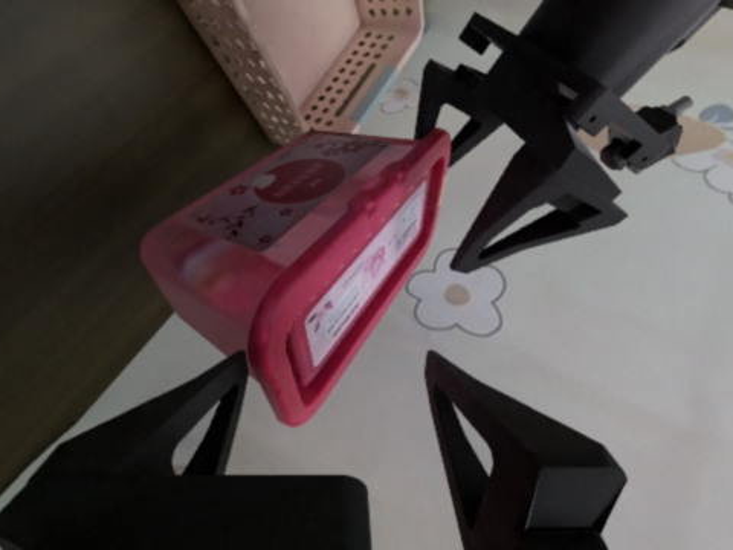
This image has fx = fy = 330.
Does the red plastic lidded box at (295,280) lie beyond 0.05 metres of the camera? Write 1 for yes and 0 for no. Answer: 1
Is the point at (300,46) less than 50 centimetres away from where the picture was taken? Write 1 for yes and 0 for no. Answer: 1
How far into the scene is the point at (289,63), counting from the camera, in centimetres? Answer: 34.0 centimetres
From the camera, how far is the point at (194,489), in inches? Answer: 2.5 inches
